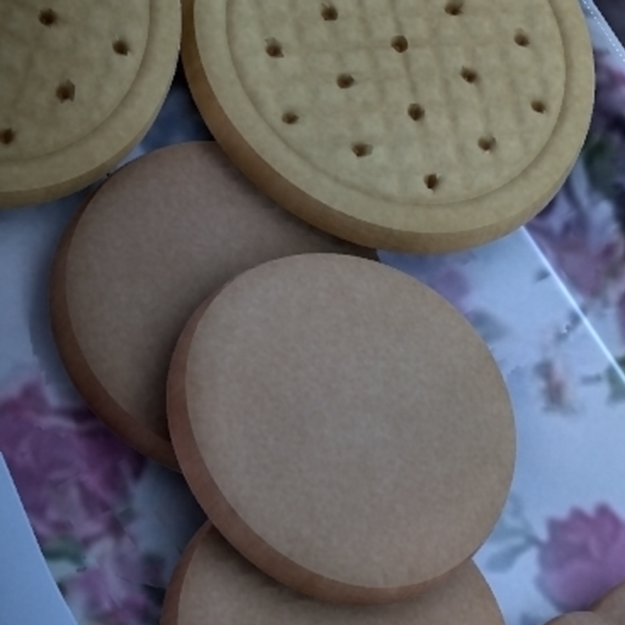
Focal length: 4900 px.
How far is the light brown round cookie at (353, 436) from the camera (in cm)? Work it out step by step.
Real size ≈ 4.3 cm
Edges: (210, 294), (473, 556)
Apparent size = sqrt((473 - 210)^2 + (556 - 294)^2) = 371 px
Distance from the camera = focal length * real size / apparent size = 4900 * 4.3 / 371 = 56.8 cm
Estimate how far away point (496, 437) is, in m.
0.570
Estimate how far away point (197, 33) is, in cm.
57.8
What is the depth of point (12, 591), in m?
0.404
